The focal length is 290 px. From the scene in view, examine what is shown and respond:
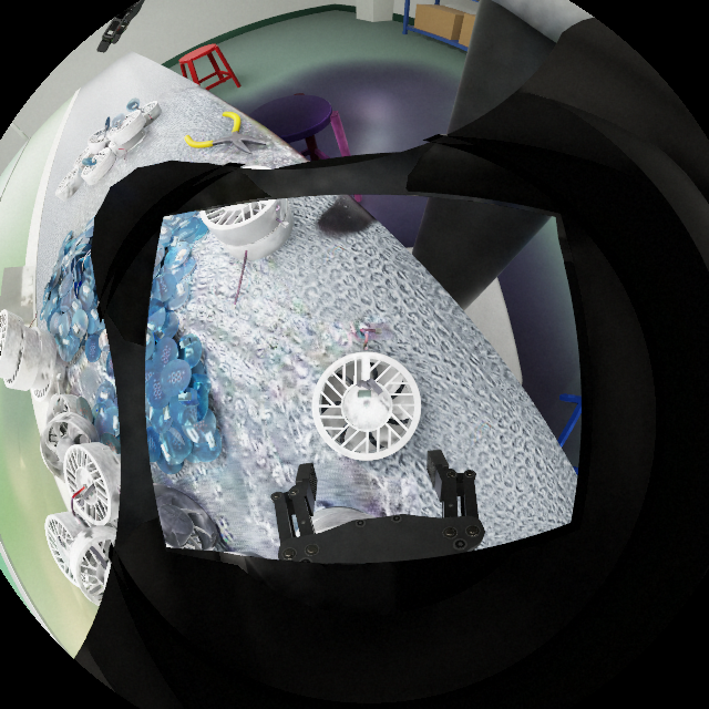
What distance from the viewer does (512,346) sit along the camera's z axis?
2.323 feet

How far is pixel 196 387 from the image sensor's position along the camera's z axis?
0.696ft

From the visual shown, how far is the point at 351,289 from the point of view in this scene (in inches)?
9.37

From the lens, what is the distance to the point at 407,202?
1110 mm

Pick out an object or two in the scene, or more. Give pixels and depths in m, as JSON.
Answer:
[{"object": "white fan housing", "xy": [366, 401], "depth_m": 0.199}, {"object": "yellow handled pliers", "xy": [240, 140], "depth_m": 0.279}]

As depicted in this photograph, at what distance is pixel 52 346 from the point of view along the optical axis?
0.203 metres

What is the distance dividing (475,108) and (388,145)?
139.9 centimetres

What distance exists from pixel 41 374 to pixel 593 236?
41.5 centimetres

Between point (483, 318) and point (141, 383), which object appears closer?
point (141, 383)

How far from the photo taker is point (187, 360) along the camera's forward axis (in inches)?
8.83

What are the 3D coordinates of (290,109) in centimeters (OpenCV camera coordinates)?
(-21.3, -82.1, 69.0)

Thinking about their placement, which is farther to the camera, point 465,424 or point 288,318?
point 288,318

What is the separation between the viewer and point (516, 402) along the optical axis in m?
0.216

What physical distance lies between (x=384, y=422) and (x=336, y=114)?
0.947 m

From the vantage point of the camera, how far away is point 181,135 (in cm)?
30.5

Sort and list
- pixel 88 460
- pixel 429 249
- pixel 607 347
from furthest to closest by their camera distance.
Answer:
pixel 429 249, pixel 88 460, pixel 607 347

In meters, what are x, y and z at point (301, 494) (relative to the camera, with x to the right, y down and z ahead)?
(-0.028, 0.075, 0.138)

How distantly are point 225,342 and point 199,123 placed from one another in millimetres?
401
